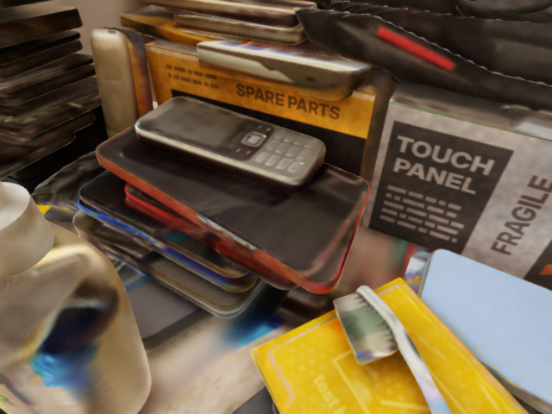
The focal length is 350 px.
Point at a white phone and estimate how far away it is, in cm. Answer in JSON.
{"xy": [319, 72], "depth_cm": 18.8}
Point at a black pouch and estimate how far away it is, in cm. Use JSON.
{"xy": [479, 83], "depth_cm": 20.4}
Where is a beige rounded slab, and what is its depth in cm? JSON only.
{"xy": [122, 48], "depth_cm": 23.0}
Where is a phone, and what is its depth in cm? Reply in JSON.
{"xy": [247, 210], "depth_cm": 18.1}
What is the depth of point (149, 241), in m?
0.192
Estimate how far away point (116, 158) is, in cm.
20.1
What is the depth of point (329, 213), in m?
0.185
